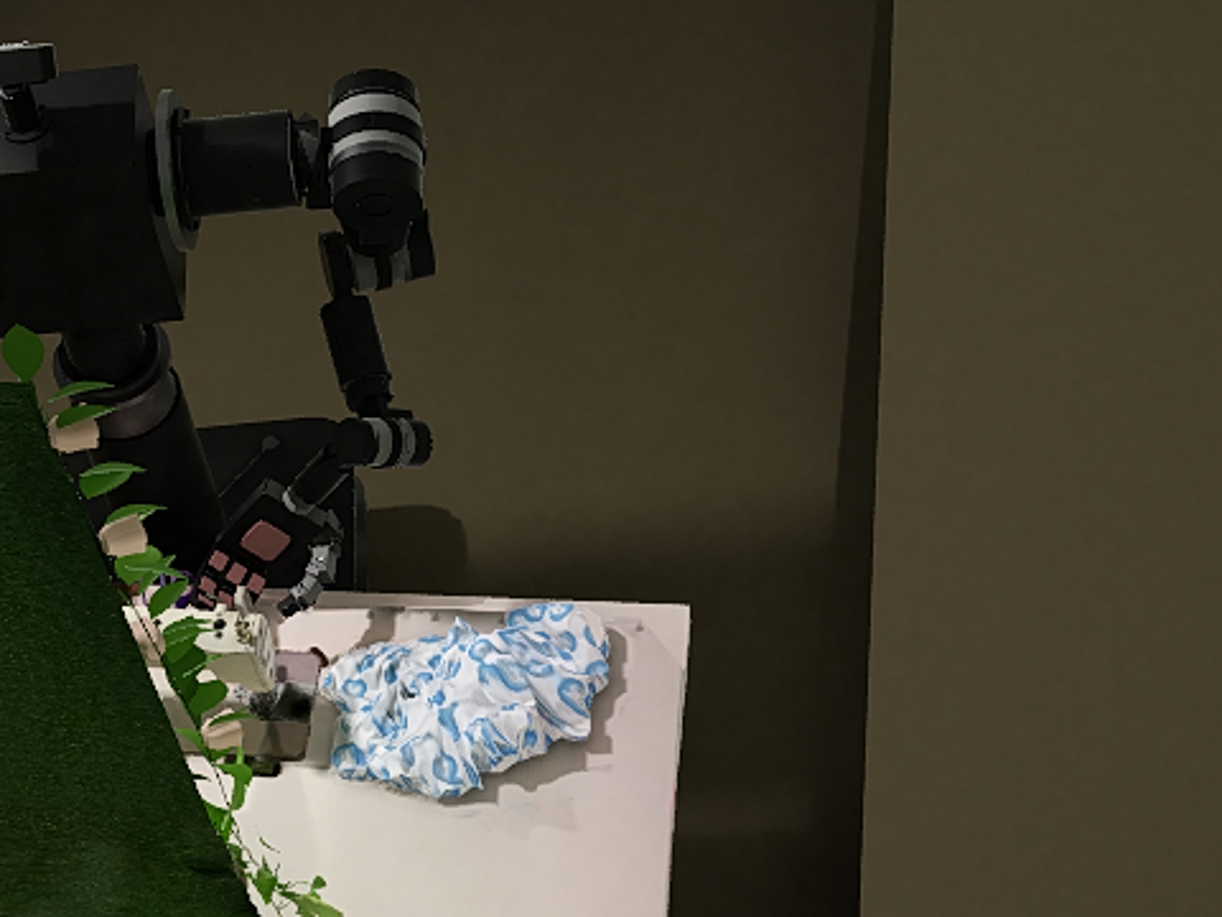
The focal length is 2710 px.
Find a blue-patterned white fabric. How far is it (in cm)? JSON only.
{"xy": [487, 722], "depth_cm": 385.5}
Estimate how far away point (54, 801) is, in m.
3.330
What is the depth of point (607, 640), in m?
3.983
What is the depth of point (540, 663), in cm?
393.7
